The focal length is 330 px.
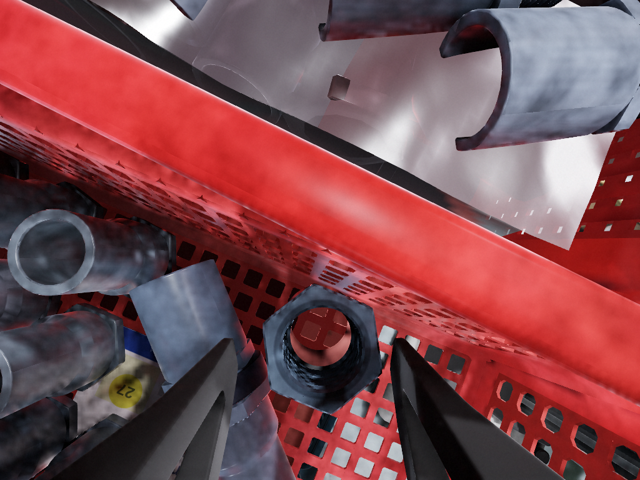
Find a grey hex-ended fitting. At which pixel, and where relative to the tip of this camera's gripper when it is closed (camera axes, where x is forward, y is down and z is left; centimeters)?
[355,360], offset (0.2, 0.4, -1.4)

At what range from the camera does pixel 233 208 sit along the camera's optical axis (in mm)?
85

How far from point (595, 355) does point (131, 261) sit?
0.446ft

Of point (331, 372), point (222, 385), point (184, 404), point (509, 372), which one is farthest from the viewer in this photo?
point (509, 372)

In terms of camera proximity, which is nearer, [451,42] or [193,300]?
[451,42]

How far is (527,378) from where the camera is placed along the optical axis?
131mm

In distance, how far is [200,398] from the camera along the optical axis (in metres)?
0.076

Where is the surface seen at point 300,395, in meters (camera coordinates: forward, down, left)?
(0.099, 0.047, 0.006)

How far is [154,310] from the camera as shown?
0.119 metres

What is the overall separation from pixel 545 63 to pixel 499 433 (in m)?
0.078

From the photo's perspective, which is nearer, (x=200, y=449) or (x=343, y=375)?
(x=200, y=449)

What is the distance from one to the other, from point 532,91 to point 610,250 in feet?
0.163

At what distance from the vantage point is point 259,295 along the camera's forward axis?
0.517 ft

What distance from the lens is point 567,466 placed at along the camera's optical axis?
1099mm

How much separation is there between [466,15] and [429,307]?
0.080 meters

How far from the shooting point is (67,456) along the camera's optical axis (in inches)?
4.94

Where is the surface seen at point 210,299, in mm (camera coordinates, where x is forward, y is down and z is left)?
(126, 22, 42)

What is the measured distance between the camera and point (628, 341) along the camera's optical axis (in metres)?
0.050

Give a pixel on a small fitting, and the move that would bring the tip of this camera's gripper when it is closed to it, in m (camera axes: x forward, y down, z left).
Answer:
(35, 367), offset (0.003, 0.006, 0.091)
